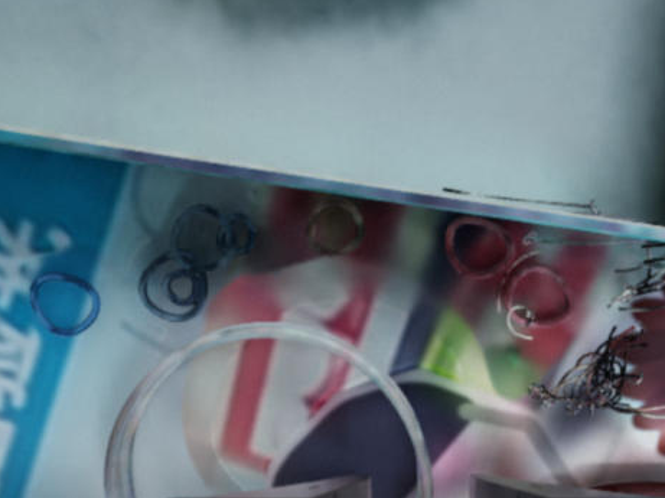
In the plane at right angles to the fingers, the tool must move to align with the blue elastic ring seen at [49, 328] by 99 mm to the left and 41 mm up.
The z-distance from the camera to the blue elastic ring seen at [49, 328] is 202 mm.
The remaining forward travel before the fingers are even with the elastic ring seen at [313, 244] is 9 mm.
